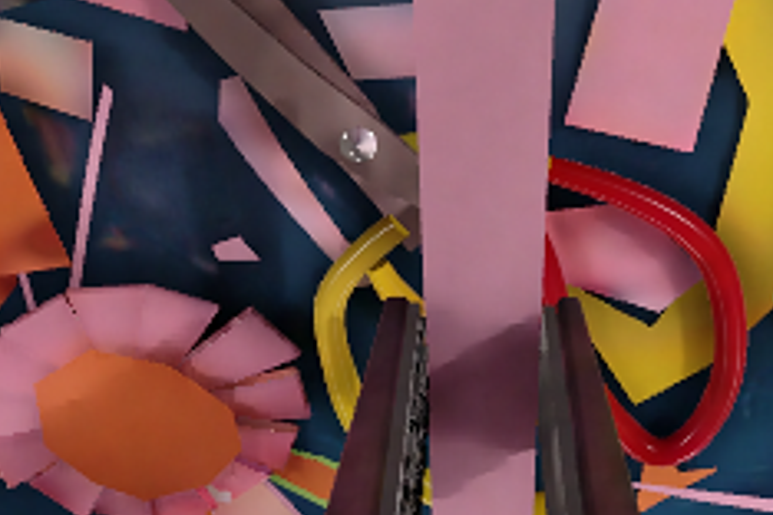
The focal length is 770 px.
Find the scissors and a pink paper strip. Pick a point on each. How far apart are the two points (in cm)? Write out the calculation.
Scissors: at (331, 123), depth ≈ 16.3 cm
Pink paper strip: at (483, 146), depth ≈ 11.9 cm
Gap across the image ≈ 3.4 cm
Depth gap = 16.3 - 11.9 = 4.4 cm
Straight-line distance = √(gap across the image² + depth gap²) = √(3.4² + 4.4²) = 5.6 cm
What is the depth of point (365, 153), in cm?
16.5
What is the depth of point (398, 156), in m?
0.167
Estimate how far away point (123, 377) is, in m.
0.195
